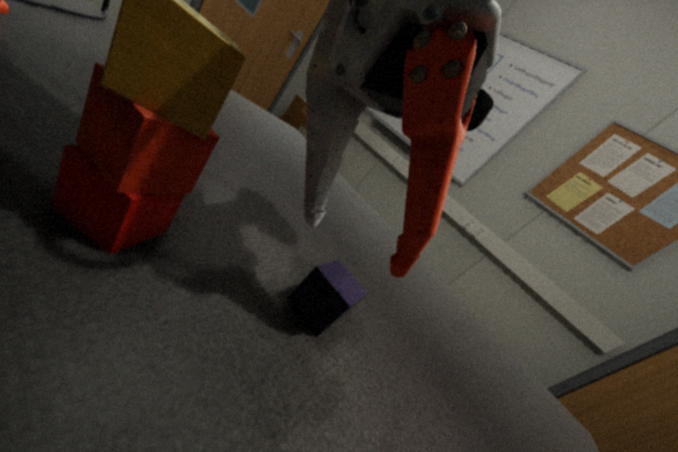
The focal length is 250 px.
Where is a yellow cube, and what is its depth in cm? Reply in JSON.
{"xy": [181, 81], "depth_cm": 7.6}
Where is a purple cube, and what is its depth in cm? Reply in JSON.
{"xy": [313, 299], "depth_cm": 14.0}
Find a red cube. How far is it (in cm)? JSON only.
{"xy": [110, 222], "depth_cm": 9.5}
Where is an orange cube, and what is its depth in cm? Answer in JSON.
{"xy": [152, 149], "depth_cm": 8.4}
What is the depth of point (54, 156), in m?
0.119
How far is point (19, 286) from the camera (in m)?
0.076
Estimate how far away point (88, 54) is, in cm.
21.8
